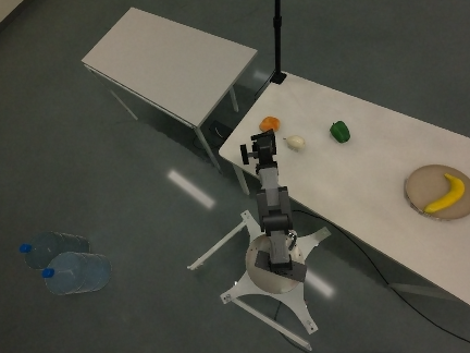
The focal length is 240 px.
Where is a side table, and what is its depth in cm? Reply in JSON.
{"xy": [171, 56], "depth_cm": 158.0}
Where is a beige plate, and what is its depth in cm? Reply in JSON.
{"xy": [429, 175], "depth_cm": 95.5}
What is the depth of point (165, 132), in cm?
231.7
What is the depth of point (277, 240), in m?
0.723
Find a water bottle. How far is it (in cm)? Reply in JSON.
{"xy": [97, 271], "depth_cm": 178.6}
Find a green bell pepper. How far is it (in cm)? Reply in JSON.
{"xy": [341, 132], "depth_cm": 105.0}
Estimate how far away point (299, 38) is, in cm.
232.0
